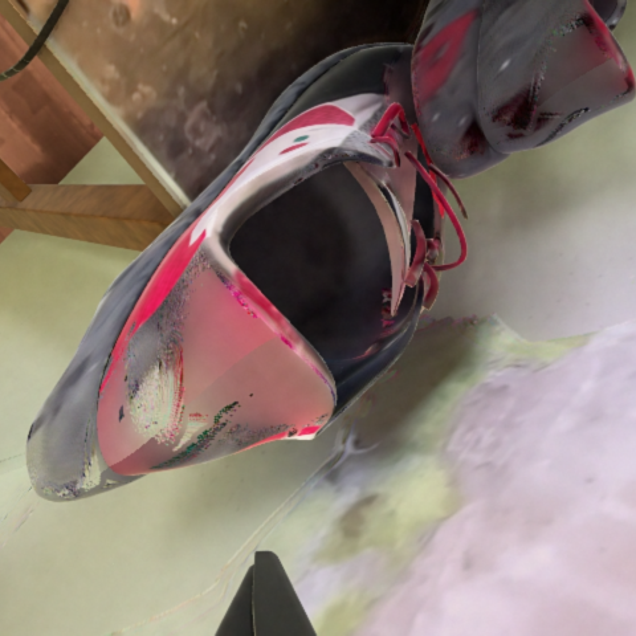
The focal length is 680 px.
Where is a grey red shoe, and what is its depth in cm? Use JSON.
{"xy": [331, 211], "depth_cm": 37.5}
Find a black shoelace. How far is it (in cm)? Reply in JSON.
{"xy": [39, 41], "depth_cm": 30.1}
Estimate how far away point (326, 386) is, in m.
0.261
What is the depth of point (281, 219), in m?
0.353
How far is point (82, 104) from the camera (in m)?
0.333
